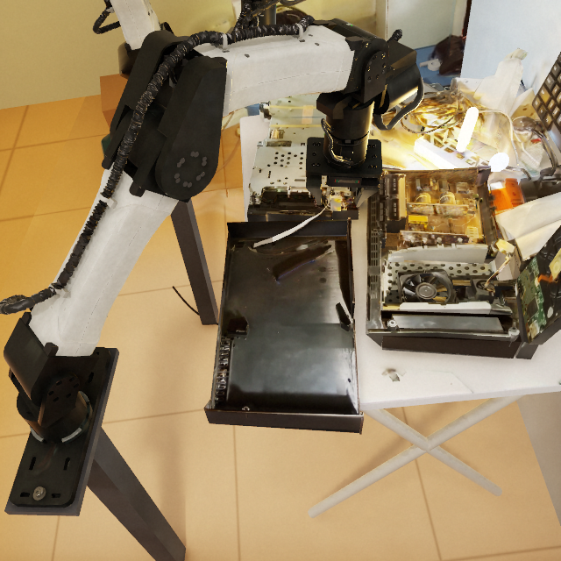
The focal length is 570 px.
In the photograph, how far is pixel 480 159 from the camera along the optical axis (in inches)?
36.22

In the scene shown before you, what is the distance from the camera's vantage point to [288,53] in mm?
552

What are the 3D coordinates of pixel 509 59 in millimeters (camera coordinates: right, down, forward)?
(381, -368, 952)

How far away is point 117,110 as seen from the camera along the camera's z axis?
1.765 ft

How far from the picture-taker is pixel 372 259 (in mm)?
780

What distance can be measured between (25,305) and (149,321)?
1.102 meters

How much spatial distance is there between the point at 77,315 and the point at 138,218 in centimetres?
11.6

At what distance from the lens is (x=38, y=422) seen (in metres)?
0.601

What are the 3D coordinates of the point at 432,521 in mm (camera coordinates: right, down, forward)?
(319, 507, 1202)

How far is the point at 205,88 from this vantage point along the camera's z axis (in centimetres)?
48.1

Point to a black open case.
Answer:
[274, 354]

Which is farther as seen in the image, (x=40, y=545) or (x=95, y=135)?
(x=95, y=135)

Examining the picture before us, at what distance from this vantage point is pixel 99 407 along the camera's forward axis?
2.296 ft

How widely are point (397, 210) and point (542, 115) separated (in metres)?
0.291

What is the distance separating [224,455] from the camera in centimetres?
134.5

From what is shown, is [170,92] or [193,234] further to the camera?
[193,234]

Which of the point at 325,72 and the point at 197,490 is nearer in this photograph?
the point at 325,72

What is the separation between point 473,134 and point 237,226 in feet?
1.422
